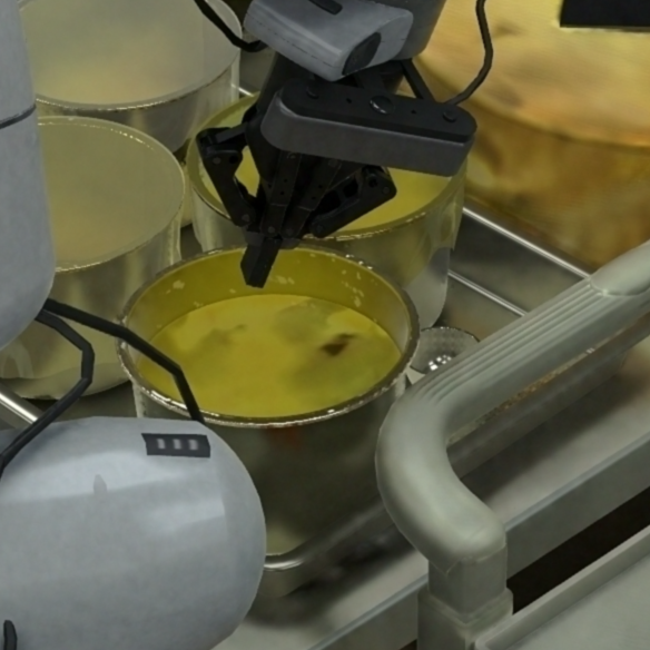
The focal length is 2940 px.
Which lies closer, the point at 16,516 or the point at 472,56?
the point at 16,516

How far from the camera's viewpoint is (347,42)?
1629 millimetres

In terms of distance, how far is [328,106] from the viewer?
163.4 centimetres

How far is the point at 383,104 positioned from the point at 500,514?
41.5 centimetres

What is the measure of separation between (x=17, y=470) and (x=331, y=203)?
24.32 inches

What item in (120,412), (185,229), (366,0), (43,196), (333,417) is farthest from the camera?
(185,229)

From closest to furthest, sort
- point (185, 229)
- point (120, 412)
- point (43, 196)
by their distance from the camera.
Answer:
1. point (43, 196)
2. point (120, 412)
3. point (185, 229)

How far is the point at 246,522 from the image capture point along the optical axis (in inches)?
48.25

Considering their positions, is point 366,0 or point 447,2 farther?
point 447,2

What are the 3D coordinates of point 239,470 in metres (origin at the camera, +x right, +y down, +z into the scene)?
(-0.036, 0.061, 1.239)

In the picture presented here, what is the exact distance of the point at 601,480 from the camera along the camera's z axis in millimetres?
2008

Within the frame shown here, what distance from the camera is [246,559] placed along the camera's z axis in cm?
122.4

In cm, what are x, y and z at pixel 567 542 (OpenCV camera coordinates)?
(17.3, 15.6, 210.9)

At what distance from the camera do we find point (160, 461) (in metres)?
1.217

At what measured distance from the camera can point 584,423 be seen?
204.3 cm

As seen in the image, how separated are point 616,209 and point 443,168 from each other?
1.527 feet

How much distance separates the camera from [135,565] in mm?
1200

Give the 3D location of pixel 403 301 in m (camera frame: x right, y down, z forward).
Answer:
(0.052, -0.016, 1.941)

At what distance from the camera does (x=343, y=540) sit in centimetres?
190.9

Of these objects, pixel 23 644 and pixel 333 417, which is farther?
pixel 333 417

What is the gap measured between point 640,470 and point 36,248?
0.929 metres

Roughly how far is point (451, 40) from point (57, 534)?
3.499 feet

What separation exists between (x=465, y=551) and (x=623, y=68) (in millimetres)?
577
